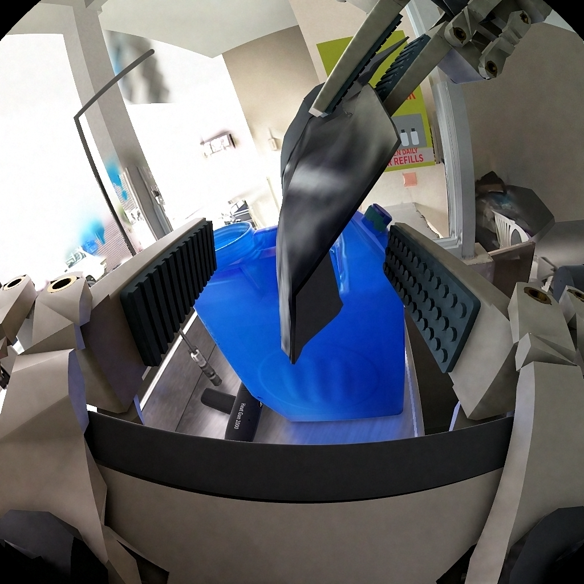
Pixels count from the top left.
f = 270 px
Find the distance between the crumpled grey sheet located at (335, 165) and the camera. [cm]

6.2 centimeters.

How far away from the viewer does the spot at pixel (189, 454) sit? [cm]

1.8 centimeters.

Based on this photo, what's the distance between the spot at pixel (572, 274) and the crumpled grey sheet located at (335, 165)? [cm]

41.5 centimeters.

